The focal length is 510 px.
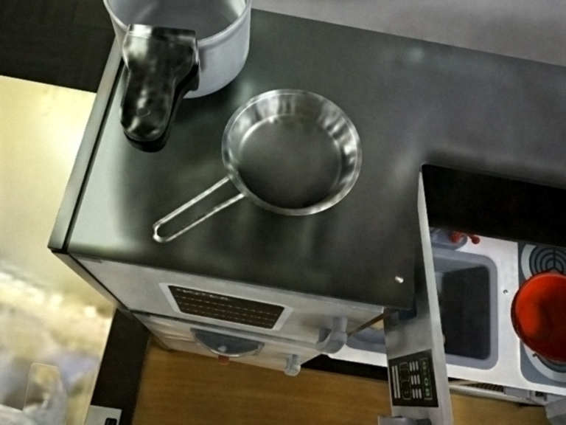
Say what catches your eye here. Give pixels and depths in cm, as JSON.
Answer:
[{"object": "steel frying pan", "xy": [290, 138], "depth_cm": 49.2}]

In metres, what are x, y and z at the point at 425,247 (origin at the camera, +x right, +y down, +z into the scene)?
(0.134, 0.033, 0.483)

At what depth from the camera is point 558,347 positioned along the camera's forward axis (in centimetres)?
65.6

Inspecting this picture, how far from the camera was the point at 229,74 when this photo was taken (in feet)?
1.586

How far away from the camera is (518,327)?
62.4 cm

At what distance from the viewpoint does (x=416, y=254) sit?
1.638ft

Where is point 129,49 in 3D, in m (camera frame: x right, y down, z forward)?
(-0.118, -0.125, 0.394)

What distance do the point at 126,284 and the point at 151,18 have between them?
27.3 centimetres

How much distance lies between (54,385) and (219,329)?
341 millimetres

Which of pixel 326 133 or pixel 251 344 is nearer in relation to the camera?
pixel 326 133

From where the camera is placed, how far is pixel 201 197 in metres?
0.436

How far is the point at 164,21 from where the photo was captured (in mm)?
523

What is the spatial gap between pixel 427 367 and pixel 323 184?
0.191 meters

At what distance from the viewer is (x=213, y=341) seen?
2.474 feet

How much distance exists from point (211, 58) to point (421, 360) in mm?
333

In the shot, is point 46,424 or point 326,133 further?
point 46,424

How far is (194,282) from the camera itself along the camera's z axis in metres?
0.467
